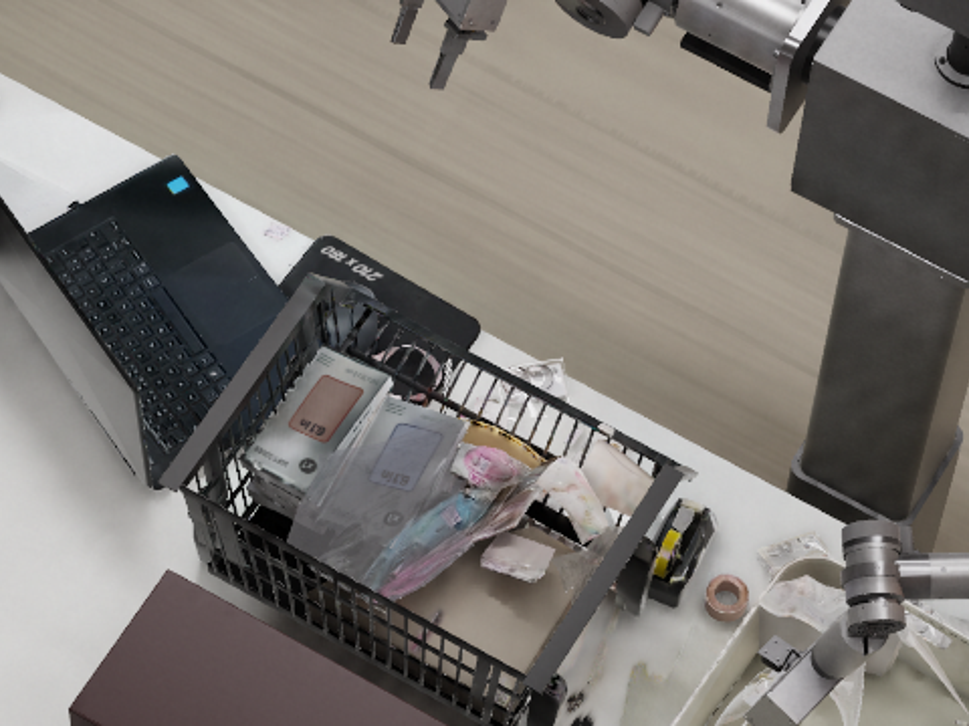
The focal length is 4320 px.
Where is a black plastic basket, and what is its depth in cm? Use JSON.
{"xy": [212, 505], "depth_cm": 431.4}
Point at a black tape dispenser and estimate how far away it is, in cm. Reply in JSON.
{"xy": [681, 543], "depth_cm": 457.4}
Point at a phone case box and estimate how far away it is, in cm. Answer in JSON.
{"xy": [285, 462], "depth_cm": 443.3}
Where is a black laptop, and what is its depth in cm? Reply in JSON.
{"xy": [132, 267], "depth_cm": 471.5}
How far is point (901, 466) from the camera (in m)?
4.947
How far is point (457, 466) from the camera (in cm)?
445.3
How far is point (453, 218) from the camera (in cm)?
609.5
